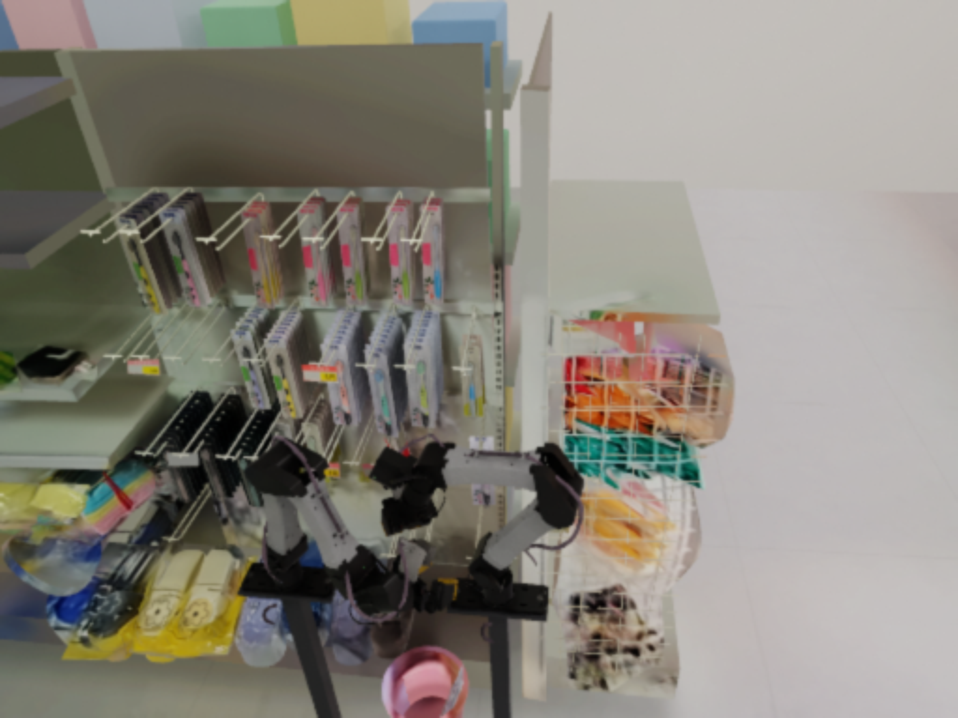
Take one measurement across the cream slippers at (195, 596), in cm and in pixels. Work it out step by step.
Physical span ≈ 32.4 cm
Opposite edges: (175, 659), (212, 549)
Span in the image = √((212 − 175)² + (659 − 549)²) = 116 px
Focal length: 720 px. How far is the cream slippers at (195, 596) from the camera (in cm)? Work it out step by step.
Distance from the camera = focal length × physical span ÷ span in the image = 720 × 32.4 ÷ 116 = 201.1 cm
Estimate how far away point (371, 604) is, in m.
1.34
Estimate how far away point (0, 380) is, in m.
1.51
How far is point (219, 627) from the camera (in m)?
1.95
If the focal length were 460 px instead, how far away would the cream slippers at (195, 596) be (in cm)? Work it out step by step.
Distance from the camera = focal length × physical span ÷ span in the image = 460 × 32.4 ÷ 116 = 128.5 cm
